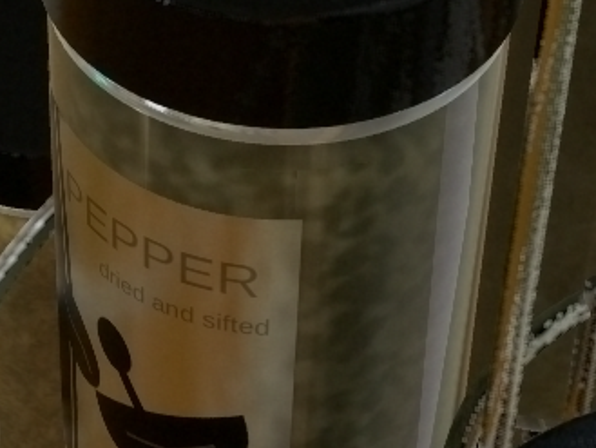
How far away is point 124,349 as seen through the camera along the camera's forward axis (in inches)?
9.73

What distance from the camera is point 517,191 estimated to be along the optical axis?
22.4 centimetres

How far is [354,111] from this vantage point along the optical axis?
0.218 m

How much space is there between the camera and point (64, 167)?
24.1cm

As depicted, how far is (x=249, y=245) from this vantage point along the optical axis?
23.0 cm

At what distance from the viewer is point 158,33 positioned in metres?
0.215

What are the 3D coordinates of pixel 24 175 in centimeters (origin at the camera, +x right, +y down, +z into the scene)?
(-4.3, -0.8, 40.6)

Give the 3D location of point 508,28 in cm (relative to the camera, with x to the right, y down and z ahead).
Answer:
(1.8, -1.7, 22.7)

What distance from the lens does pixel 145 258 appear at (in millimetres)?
236

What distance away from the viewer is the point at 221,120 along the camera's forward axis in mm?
219

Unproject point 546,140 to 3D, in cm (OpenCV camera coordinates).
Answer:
(2.1, -0.7, 21.8)

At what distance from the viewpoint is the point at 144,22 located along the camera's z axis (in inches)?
8.45
